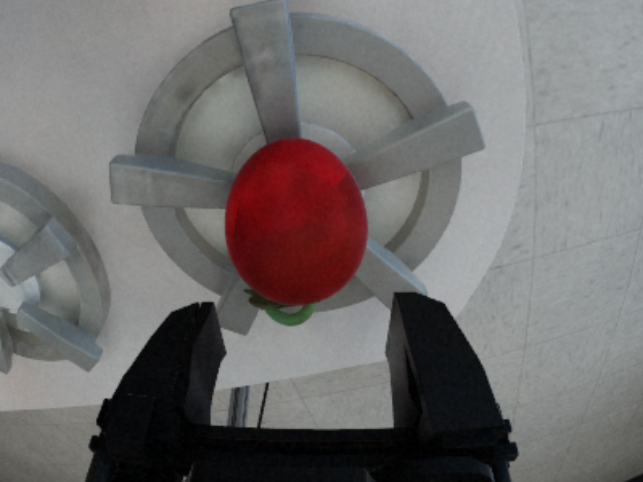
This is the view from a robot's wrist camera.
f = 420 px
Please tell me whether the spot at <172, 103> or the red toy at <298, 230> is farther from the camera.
The spot at <172, 103>.
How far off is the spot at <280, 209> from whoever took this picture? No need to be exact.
5 inches.
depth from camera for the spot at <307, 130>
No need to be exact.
6 inches.
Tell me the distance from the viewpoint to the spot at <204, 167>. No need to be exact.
6 inches.
